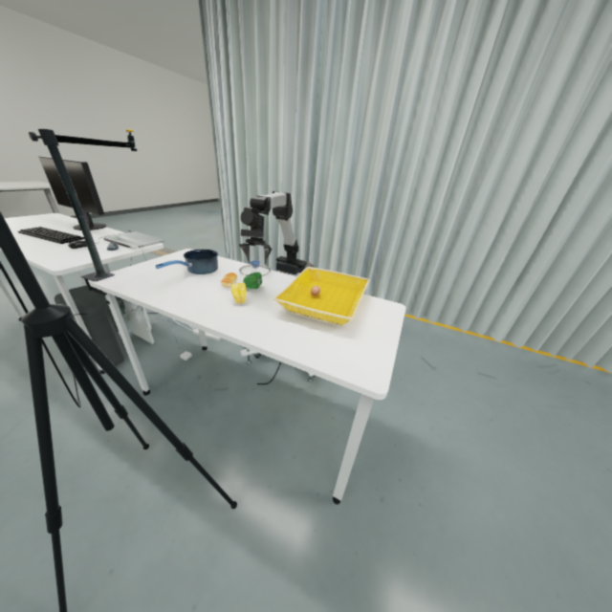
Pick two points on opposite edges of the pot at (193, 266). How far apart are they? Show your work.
Real size ~ 25.6 cm
Edges: (164, 262), (217, 262)
Apparent size = 217 - 164 = 53 px
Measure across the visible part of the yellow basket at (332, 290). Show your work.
Real size ~ 32.5 cm
Edges: (287, 285), (359, 304)
Apparent size = sqrt((359 - 287)**2 + (304 - 285)**2) = 74 px
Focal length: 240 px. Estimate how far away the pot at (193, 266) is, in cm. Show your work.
Distance = focal length * real size / apparent size = 240 * 25.6 / 53 = 115.9 cm
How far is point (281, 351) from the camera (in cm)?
82.4
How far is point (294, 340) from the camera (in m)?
0.876
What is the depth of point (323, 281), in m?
1.282
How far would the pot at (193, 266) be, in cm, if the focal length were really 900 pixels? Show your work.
Distance = focal length * real size / apparent size = 900 * 25.6 / 53 = 434.7 cm
